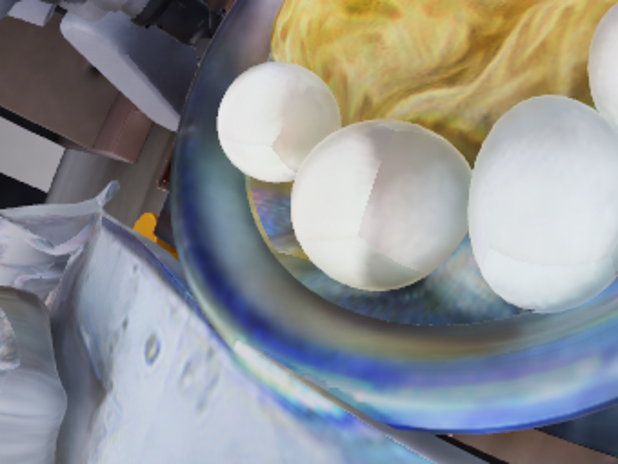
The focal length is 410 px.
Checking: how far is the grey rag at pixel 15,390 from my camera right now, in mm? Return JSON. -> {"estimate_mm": 123}
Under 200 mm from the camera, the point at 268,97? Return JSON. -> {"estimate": true}
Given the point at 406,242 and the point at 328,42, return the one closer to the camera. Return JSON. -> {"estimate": "point at 406,242"}
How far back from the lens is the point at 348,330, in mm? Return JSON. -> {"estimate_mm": 96}
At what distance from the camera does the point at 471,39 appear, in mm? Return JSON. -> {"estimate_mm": 125}
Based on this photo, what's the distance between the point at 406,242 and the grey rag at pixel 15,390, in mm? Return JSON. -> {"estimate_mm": 154}
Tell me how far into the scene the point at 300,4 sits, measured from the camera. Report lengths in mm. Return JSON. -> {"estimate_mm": 162}
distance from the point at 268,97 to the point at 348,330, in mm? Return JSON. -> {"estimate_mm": 81}
